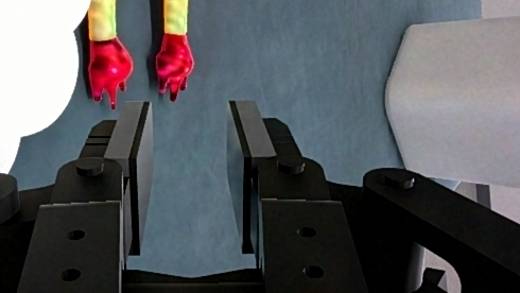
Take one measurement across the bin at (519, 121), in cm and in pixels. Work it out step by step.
True size: about 16.0 cm
Opposite edges: (490, 18), (490, 184)
Size in the image = 184 - 18 = 166 px
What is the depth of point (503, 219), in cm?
9.6
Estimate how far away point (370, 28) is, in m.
0.57
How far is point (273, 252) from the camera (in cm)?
7.9
